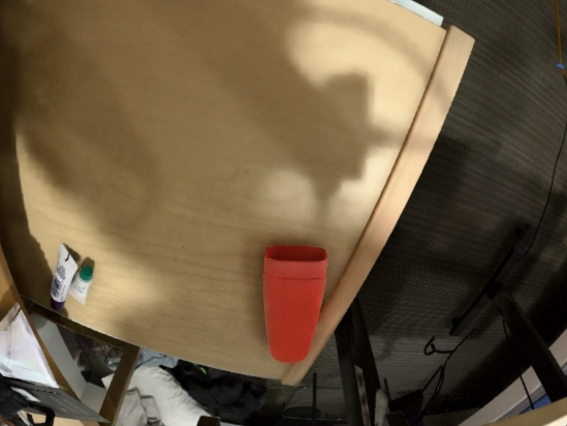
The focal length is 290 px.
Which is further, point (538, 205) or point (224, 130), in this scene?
point (538, 205)

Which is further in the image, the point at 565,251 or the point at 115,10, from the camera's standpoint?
the point at 565,251

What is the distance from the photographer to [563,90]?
0.670m

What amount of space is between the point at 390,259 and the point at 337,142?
0.983 m

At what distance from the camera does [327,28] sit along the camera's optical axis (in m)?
0.130

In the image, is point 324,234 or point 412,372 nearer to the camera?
point 324,234

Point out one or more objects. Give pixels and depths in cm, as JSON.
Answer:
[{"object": "white tube", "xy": [64, 274], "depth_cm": 19.8}, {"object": "grey cloth", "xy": [132, 414], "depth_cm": 100.1}]

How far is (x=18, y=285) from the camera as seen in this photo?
231 millimetres

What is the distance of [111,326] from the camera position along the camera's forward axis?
0.245 m

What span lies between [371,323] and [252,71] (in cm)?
128.6

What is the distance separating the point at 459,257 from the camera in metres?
1.036

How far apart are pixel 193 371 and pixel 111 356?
0.418 m

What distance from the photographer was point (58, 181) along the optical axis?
6.78 inches

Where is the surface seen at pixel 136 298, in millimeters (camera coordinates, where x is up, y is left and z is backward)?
(-73, 129, -222)

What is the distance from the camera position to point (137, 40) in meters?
0.132

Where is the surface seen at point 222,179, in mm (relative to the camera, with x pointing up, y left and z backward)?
(20, 37, -172)

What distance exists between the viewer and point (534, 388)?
2.851 feet

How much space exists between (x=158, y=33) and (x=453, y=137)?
938mm
